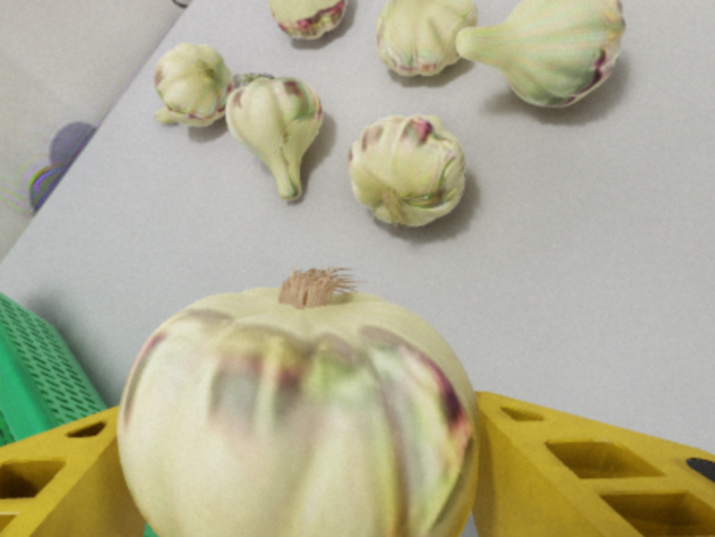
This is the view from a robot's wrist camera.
Measured from the camera, the farther of the spot at column 243, row 120 and the spot at column 649, row 493 is the spot at column 243, row 120.
In the real scene, the spot at column 243, row 120 and the spot at column 649, row 493 are separated by 10.9 inches, point to point.
In the real scene, the spot at column 114, row 517 and the pale yellow garlic bulb near column 295, row 405 are separated by 1.5 inches, point to point.
